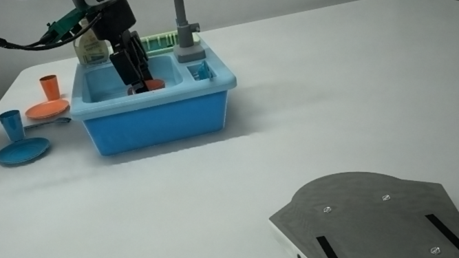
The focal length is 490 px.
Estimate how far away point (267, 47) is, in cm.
122.4
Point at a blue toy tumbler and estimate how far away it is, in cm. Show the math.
Pixel: (14, 134)
Edge pixels: (8, 110), (15, 140)
Size in the image = √((15 − 8)² + (140 − 110)²) = 31 px
Actual size ≈ 6.3 cm
Distance = focal length × actual size / size in the image = 490 × 6.3 / 31 = 99.6 cm
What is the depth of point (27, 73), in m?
1.435
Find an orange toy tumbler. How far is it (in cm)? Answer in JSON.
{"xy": [49, 83], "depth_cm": 112.4}
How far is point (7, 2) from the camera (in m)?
1.422
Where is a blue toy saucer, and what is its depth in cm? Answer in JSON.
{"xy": [34, 146], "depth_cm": 90.4}
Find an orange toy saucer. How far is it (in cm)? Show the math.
Pixel: (38, 110)
Edge pixels: (24, 114), (68, 103)
Size in the image = √((68 − 24)² + (114 − 103)²) = 45 px
Actual size ≈ 9.7 cm
Distance = focal length × actual size / size in the image = 490 × 9.7 / 45 = 105.6 cm
